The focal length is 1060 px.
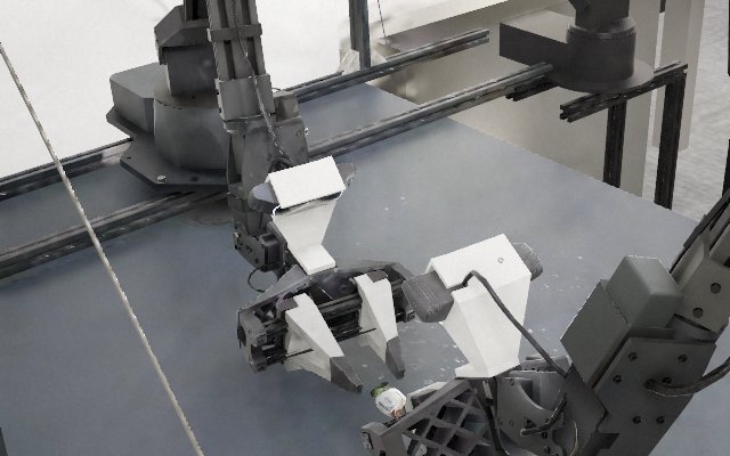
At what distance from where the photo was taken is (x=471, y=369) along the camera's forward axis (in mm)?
669

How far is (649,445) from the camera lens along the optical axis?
1.896 ft

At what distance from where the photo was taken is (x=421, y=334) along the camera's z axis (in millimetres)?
947

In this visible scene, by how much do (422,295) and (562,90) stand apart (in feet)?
5.46

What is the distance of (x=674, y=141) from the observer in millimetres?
1552

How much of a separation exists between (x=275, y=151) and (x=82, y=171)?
425mm

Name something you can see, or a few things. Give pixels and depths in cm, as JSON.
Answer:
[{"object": "candy", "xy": [382, 393], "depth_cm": 80.2}]

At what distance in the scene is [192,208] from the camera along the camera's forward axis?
46.33 inches

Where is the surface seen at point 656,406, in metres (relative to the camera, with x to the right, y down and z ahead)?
(0.152, 0.093, 0.554)

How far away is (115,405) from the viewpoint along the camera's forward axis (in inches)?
34.46

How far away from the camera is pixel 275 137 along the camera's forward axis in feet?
2.98

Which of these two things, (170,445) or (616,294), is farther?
(170,445)

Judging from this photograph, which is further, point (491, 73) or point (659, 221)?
point (491, 73)

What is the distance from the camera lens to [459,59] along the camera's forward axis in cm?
199.7

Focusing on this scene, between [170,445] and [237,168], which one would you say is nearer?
[170,445]

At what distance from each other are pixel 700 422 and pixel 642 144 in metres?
1.72

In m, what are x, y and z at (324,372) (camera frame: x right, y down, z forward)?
(-0.032, 0.113, 0.827)

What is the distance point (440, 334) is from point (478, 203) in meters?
0.26
